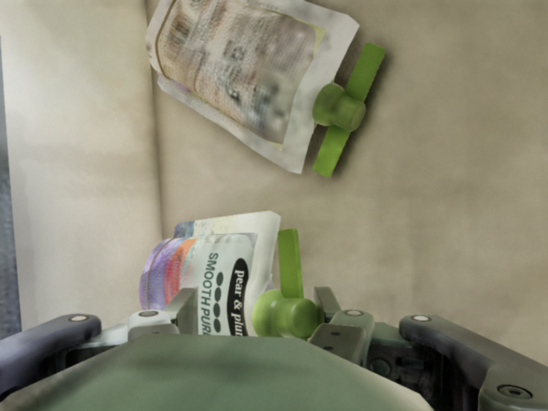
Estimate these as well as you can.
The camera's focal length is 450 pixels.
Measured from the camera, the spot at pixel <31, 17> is 257 millimeters away.
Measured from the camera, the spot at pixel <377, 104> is 211 millimeters away.
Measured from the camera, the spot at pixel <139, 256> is 301 millimeters away.
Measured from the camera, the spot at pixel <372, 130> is 213 millimeters away.
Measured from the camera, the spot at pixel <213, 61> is 243 millimeters away.
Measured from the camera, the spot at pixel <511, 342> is 178 millimeters away.
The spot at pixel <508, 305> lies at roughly 178 millimeters from the camera.
